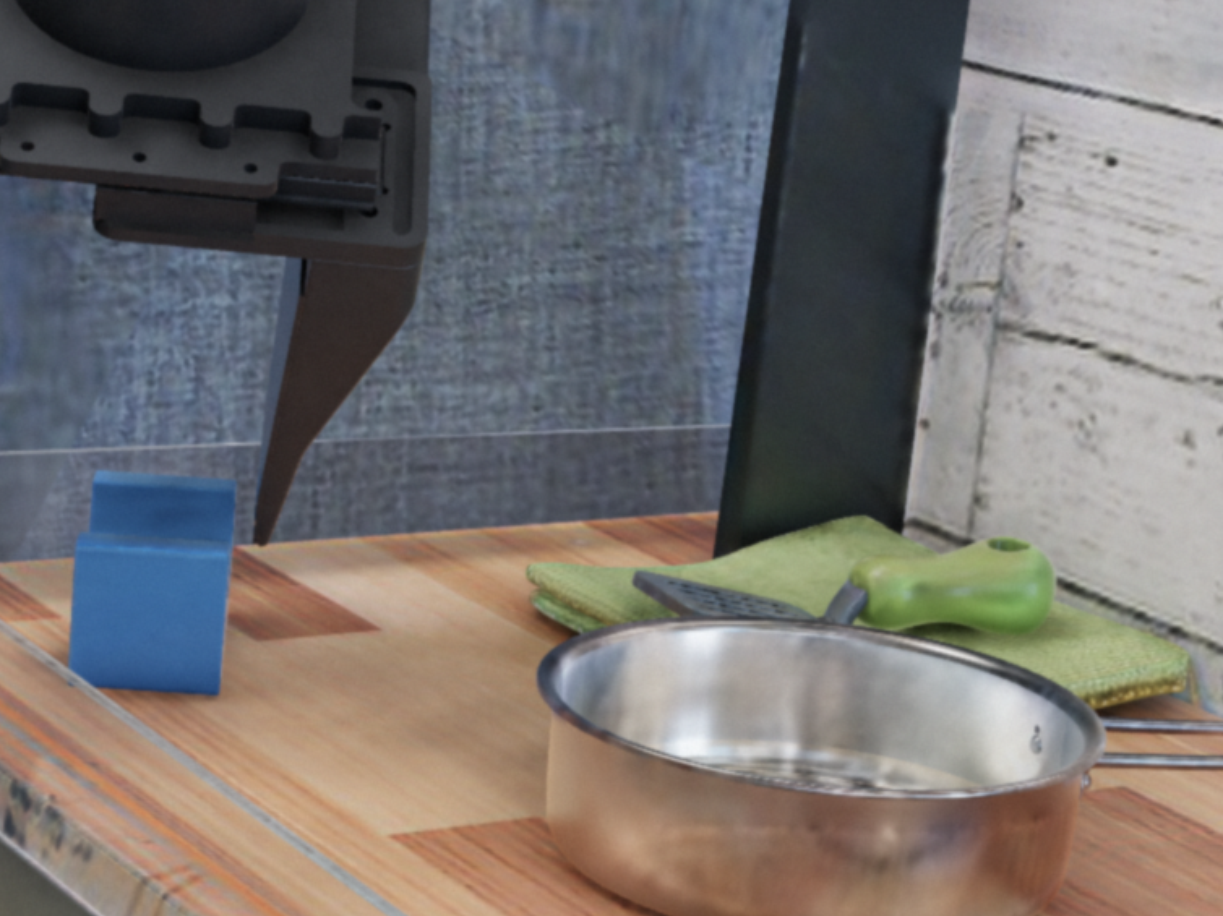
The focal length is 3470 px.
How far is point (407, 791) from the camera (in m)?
0.631
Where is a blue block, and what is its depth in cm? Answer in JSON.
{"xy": [171, 524], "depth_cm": 71.7}
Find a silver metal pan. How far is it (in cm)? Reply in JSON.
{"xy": [928, 801], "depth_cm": 56.3}
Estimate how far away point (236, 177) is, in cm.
62.1
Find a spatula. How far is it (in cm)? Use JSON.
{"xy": [986, 581], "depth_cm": 72.6}
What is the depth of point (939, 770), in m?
0.646
